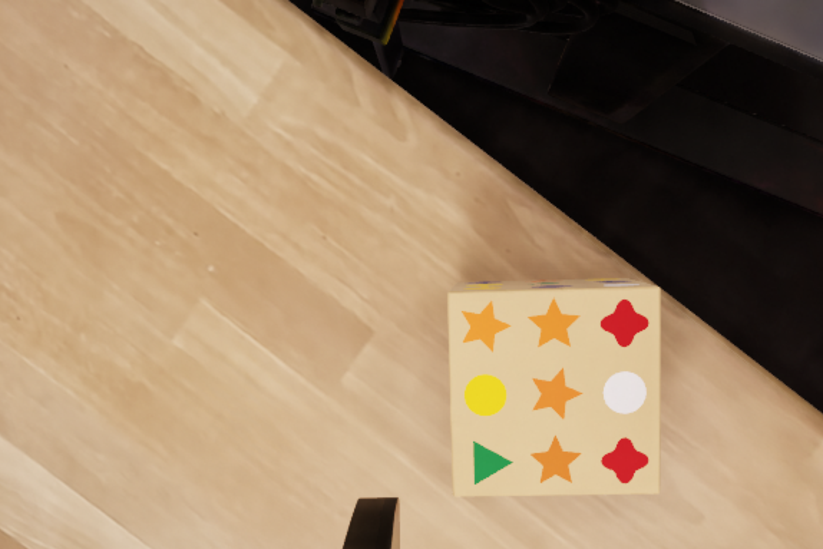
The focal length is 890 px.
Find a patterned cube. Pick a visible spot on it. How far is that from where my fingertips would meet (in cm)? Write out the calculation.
Where the fingertips would meet: at (629, 521), depth ~ 16.9 cm
Patterned cube: at (592, 366), depth ~ 23.6 cm
Ahead = object depth - fingertip depth = 23.6 - 16.9 = 6.7 cm
Right of the fingertips ~ 0.5 cm
Down from the fingertips ~ -2.8 cm
Distance = sqrt(ahead**2 + right**2 + down**2) = sqrt(6.7**2 + 0.5**2 + (-2.8)**2) = 7.3 cm
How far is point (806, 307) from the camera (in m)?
1.007
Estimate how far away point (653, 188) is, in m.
0.999
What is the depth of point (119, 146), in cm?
29.1
